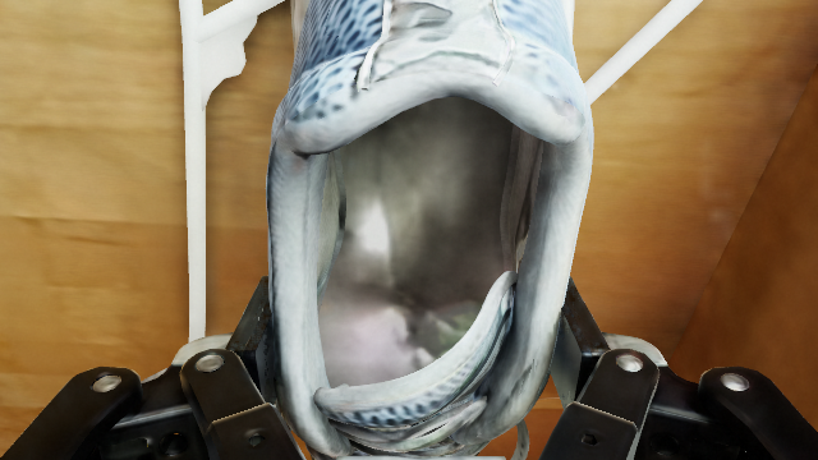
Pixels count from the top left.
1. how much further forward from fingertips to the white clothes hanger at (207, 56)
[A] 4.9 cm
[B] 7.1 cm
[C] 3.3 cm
B
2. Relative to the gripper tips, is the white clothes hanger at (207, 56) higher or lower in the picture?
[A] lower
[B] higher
B
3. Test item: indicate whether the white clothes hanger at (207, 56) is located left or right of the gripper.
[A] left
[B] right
A
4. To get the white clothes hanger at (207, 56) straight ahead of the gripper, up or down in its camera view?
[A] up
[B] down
A
